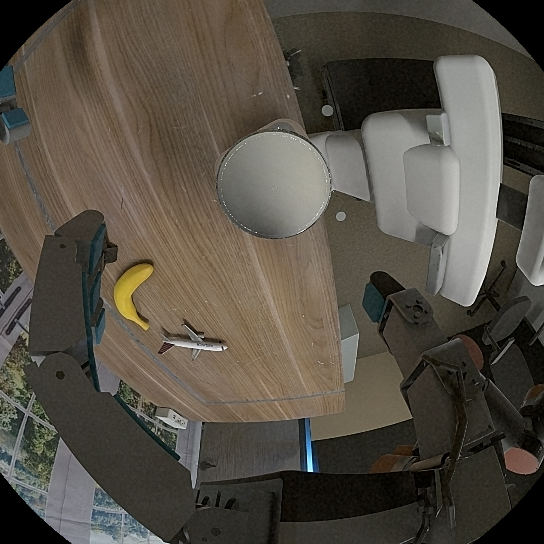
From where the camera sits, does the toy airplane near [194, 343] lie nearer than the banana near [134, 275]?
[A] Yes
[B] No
[B]
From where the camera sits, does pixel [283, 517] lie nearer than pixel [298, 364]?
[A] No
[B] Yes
[B]
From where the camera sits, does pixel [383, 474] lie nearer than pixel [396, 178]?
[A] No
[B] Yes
[B]
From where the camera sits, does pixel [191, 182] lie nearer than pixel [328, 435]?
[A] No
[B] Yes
[B]
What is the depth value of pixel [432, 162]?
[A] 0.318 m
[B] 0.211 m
[A]
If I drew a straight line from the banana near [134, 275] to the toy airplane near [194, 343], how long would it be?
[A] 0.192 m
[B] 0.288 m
[A]
